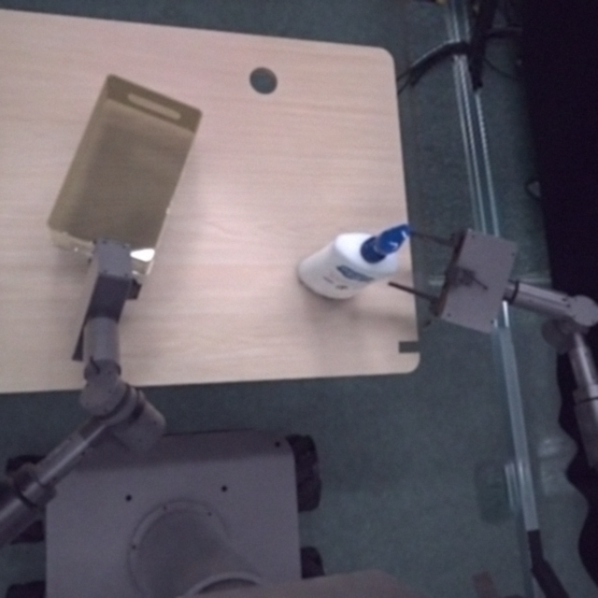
Checking: how far is the white pump bottle at (341, 256) from my camera right now?
About 93.3 centimetres.
The translucent storage bin at (132, 155) — depth?
Around 95.6 centimetres.
How far off is the point at (179, 478) from whoever took this picture?
Close to 132.1 centimetres.
What's the distance to the point at (224, 499) from the camera position?
Maybe 133.8 centimetres.
Estimate the camera's range to the point at (177, 204).
I'd say 107.2 centimetres.
How far back from the lens is the point at (352, 356)?
Close to 111.2 centimetres.
How much distance separates the camera from the point at (364, 201)?
It's roughly 116.7 centimetres from the lens.
